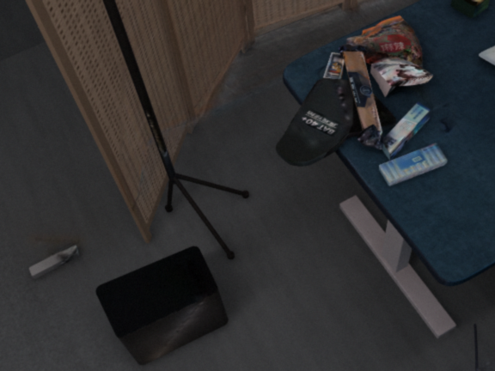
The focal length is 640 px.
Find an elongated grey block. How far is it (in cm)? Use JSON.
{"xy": [52, 263], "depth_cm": 221.4}
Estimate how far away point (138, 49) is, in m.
1.901
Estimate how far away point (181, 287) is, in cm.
187.4
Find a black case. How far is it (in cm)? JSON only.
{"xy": [145, 314], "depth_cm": 183.7}
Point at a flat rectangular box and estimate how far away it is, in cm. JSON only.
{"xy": [422, 156], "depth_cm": 145.0}
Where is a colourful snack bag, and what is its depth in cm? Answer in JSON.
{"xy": [388, 45], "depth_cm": 159.5}
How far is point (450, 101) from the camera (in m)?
1.546
